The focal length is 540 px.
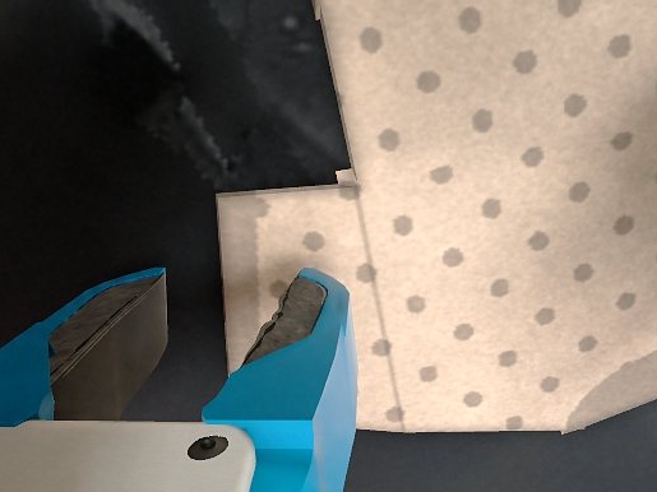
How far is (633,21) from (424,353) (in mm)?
154

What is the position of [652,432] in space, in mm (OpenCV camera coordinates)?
(160, 92, 256)

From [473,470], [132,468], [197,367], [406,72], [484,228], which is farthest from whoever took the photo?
[473,470]

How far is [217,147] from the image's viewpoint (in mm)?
206

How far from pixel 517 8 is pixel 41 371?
7.06 inches

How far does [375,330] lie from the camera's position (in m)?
0.230

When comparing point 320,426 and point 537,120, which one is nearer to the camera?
point 320,426

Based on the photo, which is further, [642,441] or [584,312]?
[642,441]

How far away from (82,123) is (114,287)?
6.8cm

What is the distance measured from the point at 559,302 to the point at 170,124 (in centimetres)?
17.3

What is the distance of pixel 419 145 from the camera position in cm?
20.0

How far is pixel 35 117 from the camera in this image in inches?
8.01

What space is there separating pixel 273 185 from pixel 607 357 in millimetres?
166

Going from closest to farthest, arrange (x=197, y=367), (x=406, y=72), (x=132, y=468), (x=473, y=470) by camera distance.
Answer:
1. (x=132, y=468)
2. (x=406, y=72)
3. (x=197, y=367)
4. (x=473, y=470)

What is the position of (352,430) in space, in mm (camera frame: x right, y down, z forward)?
(7, 49, 145)

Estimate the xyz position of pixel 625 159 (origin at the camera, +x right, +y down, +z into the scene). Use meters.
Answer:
(0.117, -0.034, 0.201)

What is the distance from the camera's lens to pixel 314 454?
10.4cm

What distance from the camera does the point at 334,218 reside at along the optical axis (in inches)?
8.33

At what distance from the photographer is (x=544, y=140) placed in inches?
7.83

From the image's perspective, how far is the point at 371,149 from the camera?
20.1cm

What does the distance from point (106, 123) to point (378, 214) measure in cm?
10.6

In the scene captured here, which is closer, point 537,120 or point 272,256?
point 537,120

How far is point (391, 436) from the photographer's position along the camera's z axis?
25.6 centimetres
